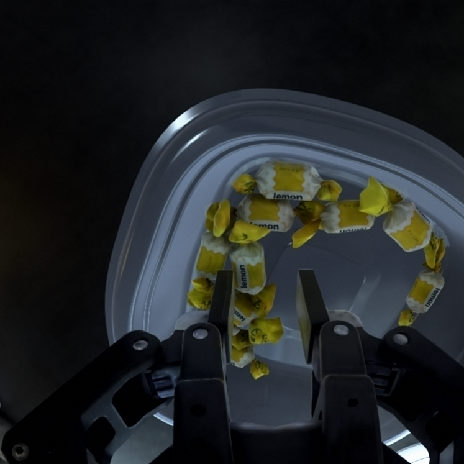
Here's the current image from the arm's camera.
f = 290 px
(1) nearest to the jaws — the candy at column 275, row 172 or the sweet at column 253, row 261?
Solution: sweet
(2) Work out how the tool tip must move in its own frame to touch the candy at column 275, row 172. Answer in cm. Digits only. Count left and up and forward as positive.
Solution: [-0.3, 5.1, 0.5]
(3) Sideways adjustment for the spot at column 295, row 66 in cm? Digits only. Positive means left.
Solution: -1.3
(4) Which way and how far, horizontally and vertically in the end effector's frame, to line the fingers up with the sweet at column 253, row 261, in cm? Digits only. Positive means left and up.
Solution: [0.5, 1.0]
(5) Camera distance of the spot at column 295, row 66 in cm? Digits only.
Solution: 10.8
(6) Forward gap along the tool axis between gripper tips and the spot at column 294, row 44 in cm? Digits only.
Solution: 1.9
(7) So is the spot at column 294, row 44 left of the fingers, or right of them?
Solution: right
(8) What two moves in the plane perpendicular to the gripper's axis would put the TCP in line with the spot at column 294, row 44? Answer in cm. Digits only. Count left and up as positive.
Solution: [-1.2, 10.6]
